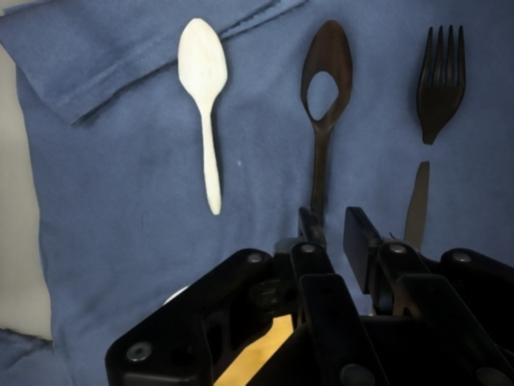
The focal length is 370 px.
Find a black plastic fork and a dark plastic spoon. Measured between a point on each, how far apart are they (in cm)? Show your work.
Black plastic fork: at (437, 106), depth ≈ 23.6 cm
Dark plastic spoon: at (335, 53), depth ≈ 23.9 cm
Difference across the image ≈ 7.2 cm
Depth difference = 23.9 − 23.6 = 0.3 cm
Total distance = √(difference across the image² + depth difference²) = √(7.2² + 0.3²) = 7.2 cm
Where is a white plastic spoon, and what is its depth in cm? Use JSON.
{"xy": [201, 48], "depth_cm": 24.0}
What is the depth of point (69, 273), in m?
0.340
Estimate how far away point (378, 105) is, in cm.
25.1
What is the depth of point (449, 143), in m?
0.254
